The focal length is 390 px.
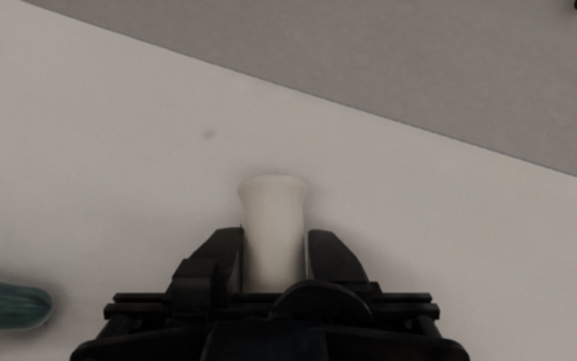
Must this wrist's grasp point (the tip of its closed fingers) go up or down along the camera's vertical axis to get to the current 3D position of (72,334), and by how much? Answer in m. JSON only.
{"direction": "down", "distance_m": 0.042}

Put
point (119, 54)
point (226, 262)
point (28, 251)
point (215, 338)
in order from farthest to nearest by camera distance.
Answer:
point (119, 54)
point (28, 251)
point (226, 262)
point (215, 338)

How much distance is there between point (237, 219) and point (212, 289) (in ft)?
0.288

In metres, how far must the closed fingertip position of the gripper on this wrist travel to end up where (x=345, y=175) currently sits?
0.065

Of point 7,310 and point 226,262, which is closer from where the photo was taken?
point 226,262

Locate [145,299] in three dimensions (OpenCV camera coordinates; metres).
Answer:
(-0.044, 0.037, 0.122)

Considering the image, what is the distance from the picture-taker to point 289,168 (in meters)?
0.210

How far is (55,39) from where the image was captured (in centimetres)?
24.8

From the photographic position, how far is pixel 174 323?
108mm

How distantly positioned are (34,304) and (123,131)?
0.098 meters

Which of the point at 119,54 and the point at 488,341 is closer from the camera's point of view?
the point at 488,341

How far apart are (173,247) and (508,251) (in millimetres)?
164

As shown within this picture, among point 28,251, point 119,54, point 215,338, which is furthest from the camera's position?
point 119,54

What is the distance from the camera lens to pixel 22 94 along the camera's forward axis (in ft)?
0.770

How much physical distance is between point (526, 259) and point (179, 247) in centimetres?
16.9

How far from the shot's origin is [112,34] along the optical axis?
24.8 centimetres

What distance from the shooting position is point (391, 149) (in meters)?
0.211

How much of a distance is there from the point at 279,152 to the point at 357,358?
131 mm

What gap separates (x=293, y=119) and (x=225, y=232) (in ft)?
0.298

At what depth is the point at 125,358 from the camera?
3.90 inches

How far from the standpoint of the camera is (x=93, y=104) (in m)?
0.230

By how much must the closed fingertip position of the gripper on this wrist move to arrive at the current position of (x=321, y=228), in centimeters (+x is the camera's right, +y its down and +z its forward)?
(2.1, -0.6, 3.5)

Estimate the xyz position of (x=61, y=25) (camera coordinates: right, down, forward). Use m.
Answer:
(-0.146, -0.100, 0.252)

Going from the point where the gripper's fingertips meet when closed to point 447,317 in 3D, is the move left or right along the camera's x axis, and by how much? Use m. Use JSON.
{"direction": "right", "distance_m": 0.078}

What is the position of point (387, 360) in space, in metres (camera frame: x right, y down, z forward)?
(0.025, 0.045, 0.099)

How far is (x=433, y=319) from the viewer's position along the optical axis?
11.6 centimetres

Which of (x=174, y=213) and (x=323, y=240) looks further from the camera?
(x=174, y=213)
